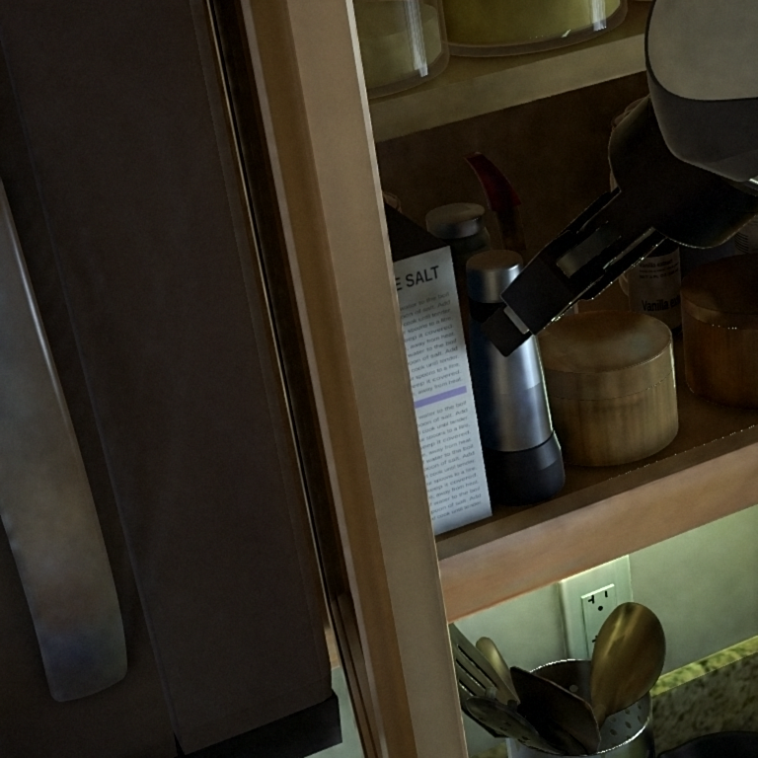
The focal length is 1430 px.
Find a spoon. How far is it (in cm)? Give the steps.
Pixel: (612, 687)
Opposite edges: (617, 712), (639, 604)
Apparent size = √((639 − 617)² + (712 − 604)²) = 110 px
True size ≈ 9.0 cm
Distance from the camera = focal length × true size ÷ apparent size = 1430 × 9.0 ÷ 110 = 117.0 cm
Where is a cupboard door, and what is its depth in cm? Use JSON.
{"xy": [393, 659], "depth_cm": 33.8}
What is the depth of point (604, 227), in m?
0.67
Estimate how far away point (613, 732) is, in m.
1.27
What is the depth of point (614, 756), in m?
1.11
